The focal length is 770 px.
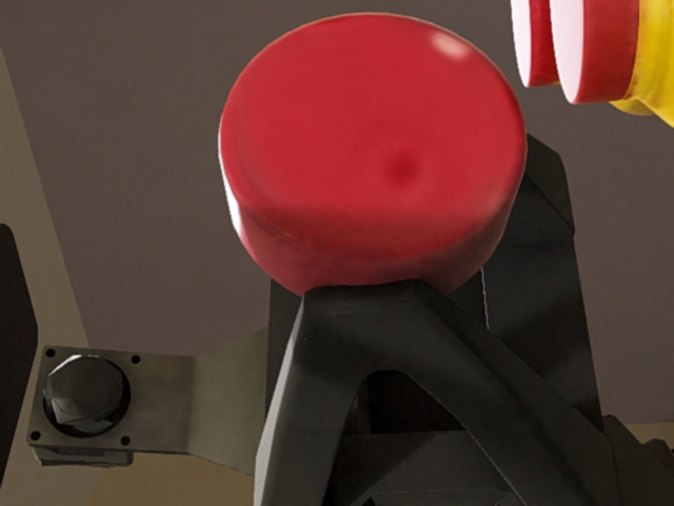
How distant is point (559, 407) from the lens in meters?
0.121

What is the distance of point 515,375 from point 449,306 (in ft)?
0.069

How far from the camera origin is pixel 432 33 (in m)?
0.100

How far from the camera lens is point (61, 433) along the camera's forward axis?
187 mm

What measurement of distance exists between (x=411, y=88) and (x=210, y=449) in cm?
12.5

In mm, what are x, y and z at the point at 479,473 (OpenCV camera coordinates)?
(25, 39, 135)

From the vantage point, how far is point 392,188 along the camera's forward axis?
89mm

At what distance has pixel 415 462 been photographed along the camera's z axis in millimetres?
138

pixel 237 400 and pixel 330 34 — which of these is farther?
pixel 237 400

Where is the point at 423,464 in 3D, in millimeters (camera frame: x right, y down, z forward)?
(15, 38, 137)

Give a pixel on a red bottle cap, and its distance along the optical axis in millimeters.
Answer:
(407, 174), 89 millimeters

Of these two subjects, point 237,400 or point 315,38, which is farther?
point 237,400

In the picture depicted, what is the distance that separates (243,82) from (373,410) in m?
0.105

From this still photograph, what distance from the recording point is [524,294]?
0.164 metres

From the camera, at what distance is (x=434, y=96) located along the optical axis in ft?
0.310

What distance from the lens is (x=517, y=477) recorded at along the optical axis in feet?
0.390

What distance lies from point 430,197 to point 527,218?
7.3 cm

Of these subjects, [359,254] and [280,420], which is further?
[280,420]
